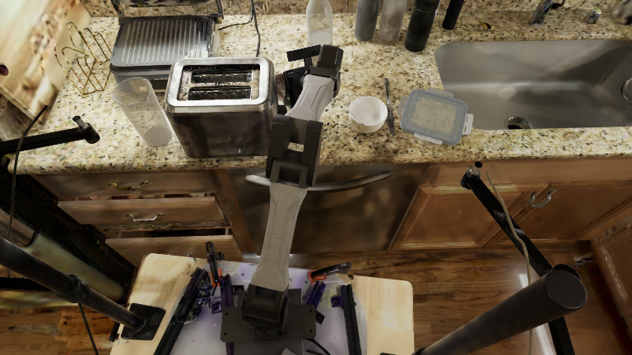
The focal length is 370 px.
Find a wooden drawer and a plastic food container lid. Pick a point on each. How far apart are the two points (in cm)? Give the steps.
Wooden drawer: at (137, 209), depth ≈ 118.5 cm
Plastic food container lid: at (426, 105), depth ≈ 110.3 cm
Gap in the image plane ≈ 94.4 cm
Depth gap = 118.5 − 110.3 = 8.2 cm
Total distance = √(gap in the image plane² + depth gap²) = √(94.4² + 8.2²) = 94.8 cm
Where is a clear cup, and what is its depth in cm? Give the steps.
Position in the image: (132, 94)
Edges: (124, 80), (168, 142)
Size in the image = √((168 − 124)² + (142 − 80)²) = 76 px
Real size ≈ 19.0 cm
Distance from the camera = focal length × real size / size in the image = 370 × 19.0 / 76 = 92.5 cm
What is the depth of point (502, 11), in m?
1.355
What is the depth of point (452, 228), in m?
1.538
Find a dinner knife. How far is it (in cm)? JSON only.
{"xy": [386, 81], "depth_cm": 115.5}
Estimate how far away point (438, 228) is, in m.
1.524
